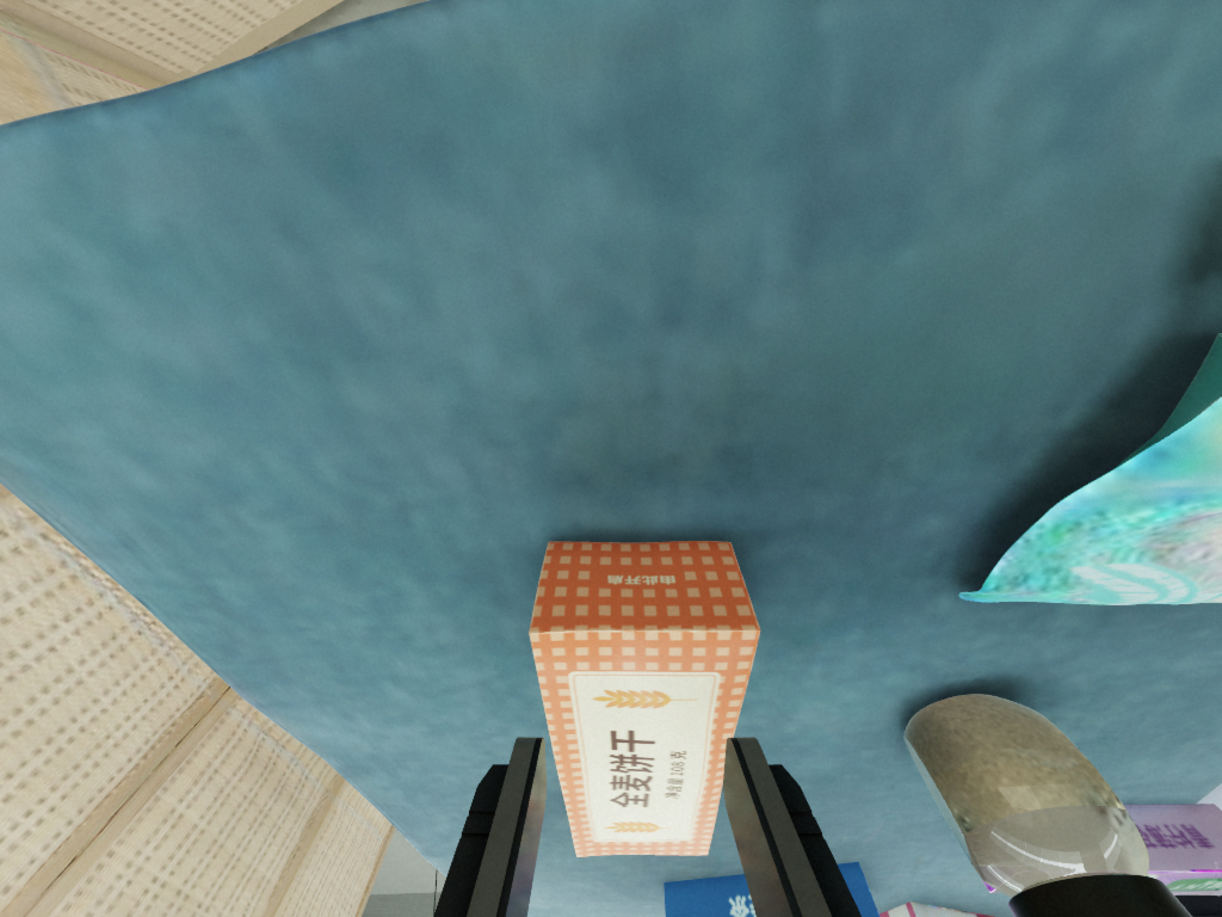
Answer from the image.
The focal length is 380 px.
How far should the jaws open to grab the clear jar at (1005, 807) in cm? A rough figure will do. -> 8
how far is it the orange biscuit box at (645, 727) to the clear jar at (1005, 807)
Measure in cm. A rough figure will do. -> 19
